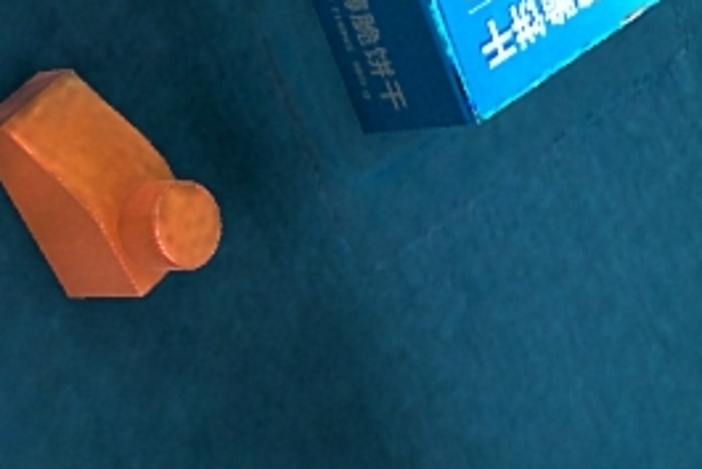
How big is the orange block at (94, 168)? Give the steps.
Physical size: about 7.3 cm
Endpoints: (37, 71), (159, 280)
Size in the image = sqrt((159 - 37)^2 + (280 - 71)^2) = 242 px
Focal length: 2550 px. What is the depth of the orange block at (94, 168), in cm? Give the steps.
Distance = focal length * physical size / size in the image = 2550 * 7.3 / 242 = 76.9 cm
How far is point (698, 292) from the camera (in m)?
0.942
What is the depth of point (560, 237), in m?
0.902
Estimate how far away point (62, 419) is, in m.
0.773
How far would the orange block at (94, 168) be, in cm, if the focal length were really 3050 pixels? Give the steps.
Distance = focal length * physical size / size in the image = 3050 * 7.3 / 242 = 92.0 cm
